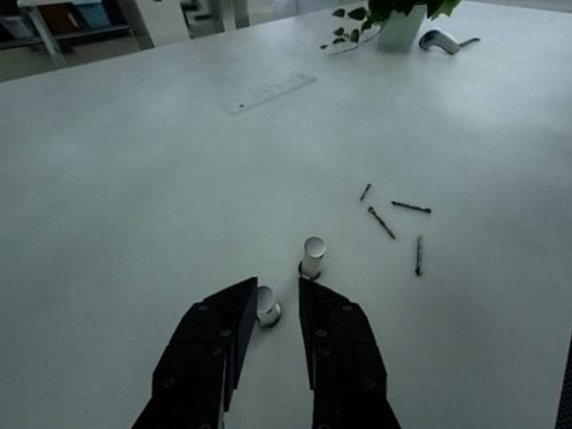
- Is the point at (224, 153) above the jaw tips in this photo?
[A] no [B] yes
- B
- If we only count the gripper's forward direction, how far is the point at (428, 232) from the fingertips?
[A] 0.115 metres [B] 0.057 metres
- A
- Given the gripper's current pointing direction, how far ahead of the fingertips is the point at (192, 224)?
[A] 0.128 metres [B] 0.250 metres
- A
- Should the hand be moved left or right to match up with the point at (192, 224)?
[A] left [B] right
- A
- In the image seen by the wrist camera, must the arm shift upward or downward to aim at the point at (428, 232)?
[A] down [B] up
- B
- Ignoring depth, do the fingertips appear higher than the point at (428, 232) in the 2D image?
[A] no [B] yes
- A
